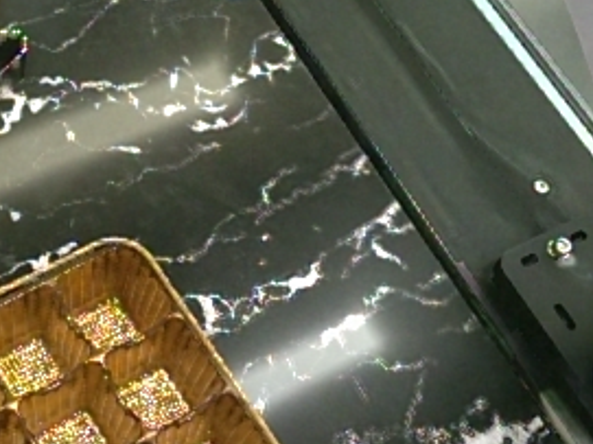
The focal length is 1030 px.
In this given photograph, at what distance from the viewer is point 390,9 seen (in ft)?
2.134

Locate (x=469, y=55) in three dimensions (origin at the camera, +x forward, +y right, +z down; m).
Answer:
(0.646, 0.104, -0.100)

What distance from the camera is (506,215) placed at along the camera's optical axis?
1.961ft

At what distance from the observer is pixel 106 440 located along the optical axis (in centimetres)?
47.3

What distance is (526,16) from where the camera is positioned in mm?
677

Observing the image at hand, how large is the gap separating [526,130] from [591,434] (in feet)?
0.601

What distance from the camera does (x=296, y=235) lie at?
56.4 cm

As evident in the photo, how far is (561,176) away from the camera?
2.024 feet

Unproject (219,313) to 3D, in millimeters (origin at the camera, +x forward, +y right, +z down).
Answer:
(531, -40, 48)

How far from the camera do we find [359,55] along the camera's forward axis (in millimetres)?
630

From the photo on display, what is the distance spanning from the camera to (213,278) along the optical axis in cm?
54.0

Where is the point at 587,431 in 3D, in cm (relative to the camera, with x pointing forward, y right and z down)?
(54.6, 15.0, 11.0)

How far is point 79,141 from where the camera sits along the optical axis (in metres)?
0.561
